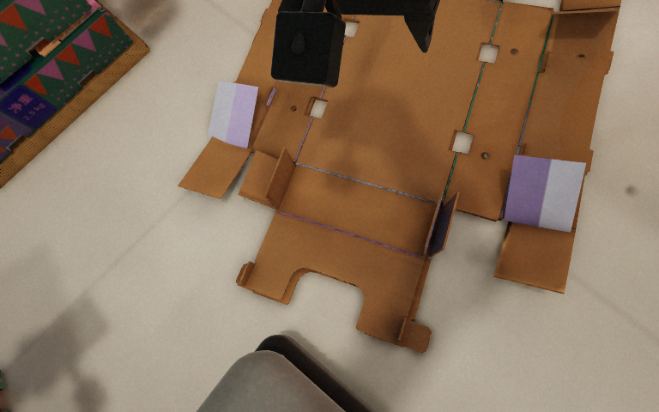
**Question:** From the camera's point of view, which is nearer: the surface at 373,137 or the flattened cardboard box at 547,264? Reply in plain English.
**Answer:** The flattened cardboard box at 547,264 is closest.

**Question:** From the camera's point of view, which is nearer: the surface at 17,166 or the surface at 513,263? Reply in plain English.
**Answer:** The surface at 513,263 is closest.

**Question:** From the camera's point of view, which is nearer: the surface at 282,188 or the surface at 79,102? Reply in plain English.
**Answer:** The surface at 282,188 is closest.

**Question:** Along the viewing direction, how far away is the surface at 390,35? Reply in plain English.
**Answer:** Close to 70.3 centimeters.

